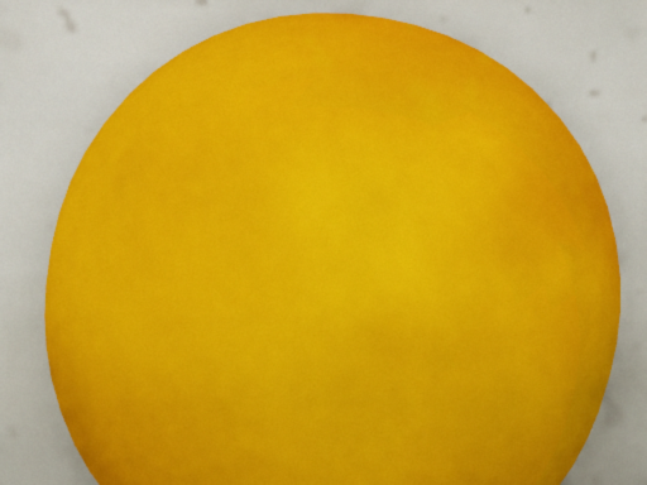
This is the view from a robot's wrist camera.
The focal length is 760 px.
how far apart the point at x=418, y=231 and the point at x=581, y=385
Use m.
Approx. 0.021m
Could you work out the distance between the point at x=377, y=462 and the orange toy fruit @ x=307, y=257? Use m.
Approx. 0.017m
Check: the orange toy fruit @ x=307, y=257 nearer than 0.093m to camera? Return a boolean.
True
Camera-wise, the point at x=113, y=178 or the point at x=641, y=71, which is closer?
The point at x=113, y=178
